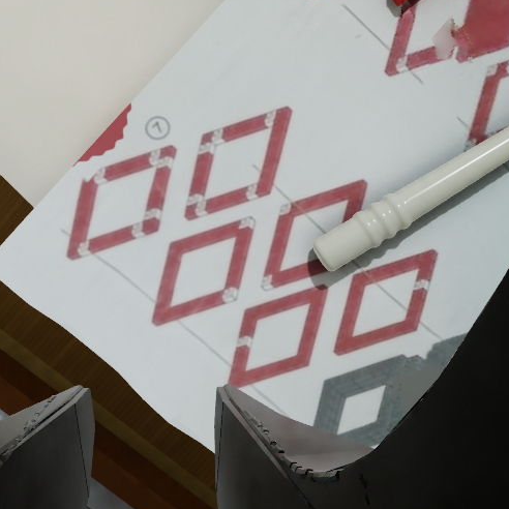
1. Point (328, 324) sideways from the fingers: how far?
68 millimeters to the right
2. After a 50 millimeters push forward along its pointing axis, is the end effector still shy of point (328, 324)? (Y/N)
Y
